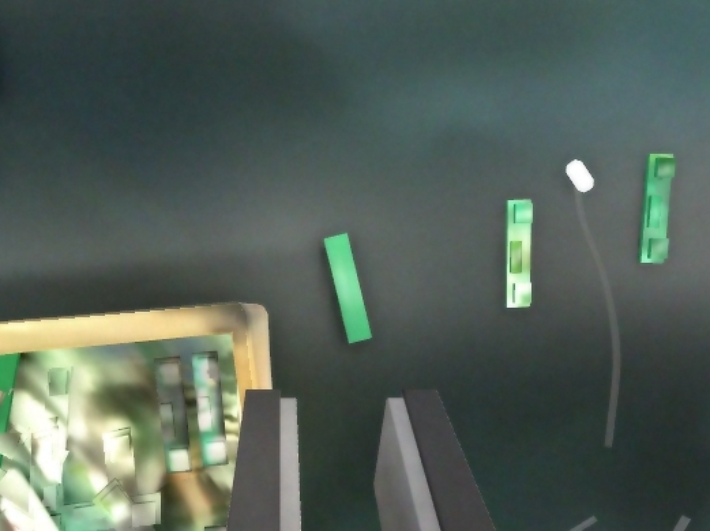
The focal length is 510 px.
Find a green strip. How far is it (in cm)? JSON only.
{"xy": [521, 208], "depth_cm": 18.4}
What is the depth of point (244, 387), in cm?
12.9
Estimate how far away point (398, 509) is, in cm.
8.7
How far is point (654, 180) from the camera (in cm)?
18.6
